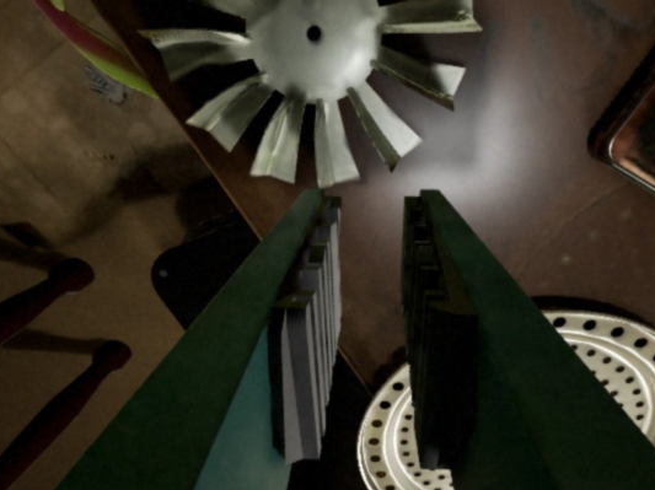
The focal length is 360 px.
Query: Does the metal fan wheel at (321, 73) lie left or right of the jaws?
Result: Left.
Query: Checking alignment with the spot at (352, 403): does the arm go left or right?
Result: Left.
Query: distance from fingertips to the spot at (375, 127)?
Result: Approx. 0.060 m.
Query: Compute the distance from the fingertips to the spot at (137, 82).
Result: Approx. 0.114 m.
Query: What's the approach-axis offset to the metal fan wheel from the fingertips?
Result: Approx. 0.057 m.
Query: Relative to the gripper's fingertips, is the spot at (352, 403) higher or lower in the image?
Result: Lower.
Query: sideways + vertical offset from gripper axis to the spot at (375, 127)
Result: 0.001 m right, then 0.018 m up.
